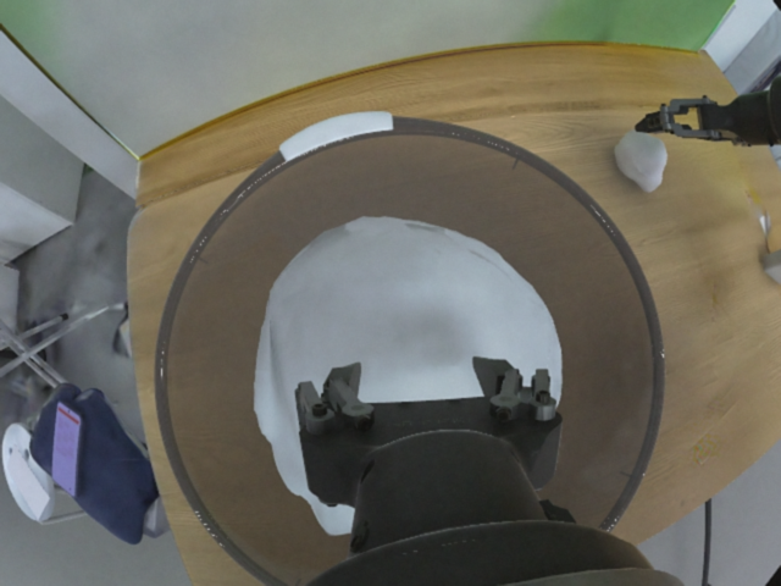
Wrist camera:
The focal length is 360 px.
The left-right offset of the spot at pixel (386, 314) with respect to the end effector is 2.1 cm to the left.
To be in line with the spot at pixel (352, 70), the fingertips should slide 7.7 cm to the left.
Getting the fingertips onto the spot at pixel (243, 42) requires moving 19.8 cm to the left, 33.7 cm up and 14.1 cm forward.
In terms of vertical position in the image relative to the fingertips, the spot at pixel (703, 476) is further down.
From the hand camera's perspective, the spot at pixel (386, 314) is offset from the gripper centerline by 2.7 cm up.
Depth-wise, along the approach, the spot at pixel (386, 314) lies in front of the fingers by 3.0 cm.
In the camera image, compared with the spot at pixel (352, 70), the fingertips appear lower.
